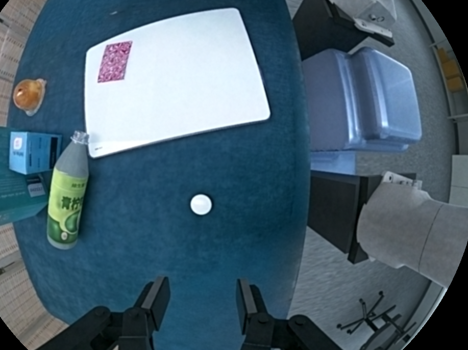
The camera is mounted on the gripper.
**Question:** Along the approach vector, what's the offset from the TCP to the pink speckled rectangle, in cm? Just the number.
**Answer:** 14.1

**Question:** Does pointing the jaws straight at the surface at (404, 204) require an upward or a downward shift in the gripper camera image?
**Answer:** up

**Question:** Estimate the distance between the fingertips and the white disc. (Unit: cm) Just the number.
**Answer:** 14.4

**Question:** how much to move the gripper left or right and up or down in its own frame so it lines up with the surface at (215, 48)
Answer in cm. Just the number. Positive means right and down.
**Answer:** [1.0, -26.7]

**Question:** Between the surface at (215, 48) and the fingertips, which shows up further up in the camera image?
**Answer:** the surface at (215, 48)

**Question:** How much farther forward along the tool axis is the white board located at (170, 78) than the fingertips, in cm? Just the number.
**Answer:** 14.3

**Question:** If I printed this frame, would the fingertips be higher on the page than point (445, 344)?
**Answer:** yes

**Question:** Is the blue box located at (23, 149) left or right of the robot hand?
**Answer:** left

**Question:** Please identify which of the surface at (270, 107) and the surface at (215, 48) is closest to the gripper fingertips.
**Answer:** surface at (270, 107)

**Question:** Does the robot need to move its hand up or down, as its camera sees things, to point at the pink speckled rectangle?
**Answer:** up

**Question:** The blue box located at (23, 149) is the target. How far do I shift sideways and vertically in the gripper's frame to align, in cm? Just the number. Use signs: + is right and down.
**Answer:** [-29.0, -11.2]

